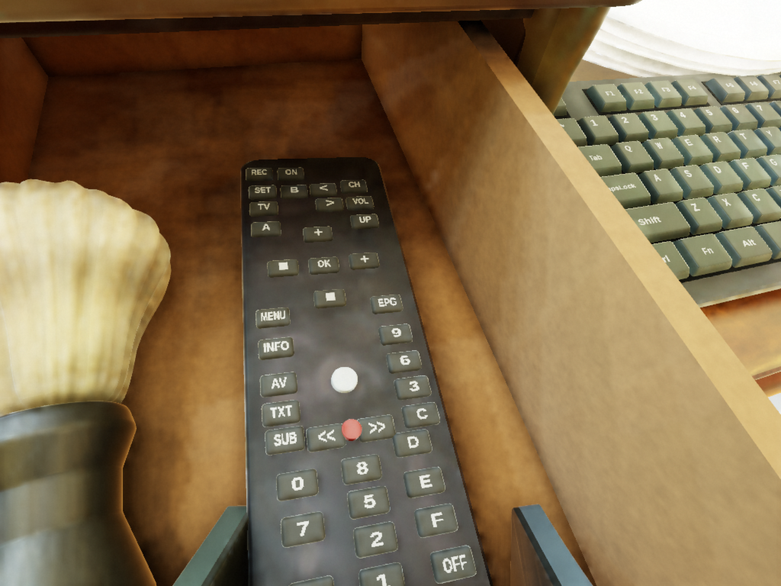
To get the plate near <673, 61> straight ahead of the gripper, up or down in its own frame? up
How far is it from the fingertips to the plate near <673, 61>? roughly 30.1 centimeters
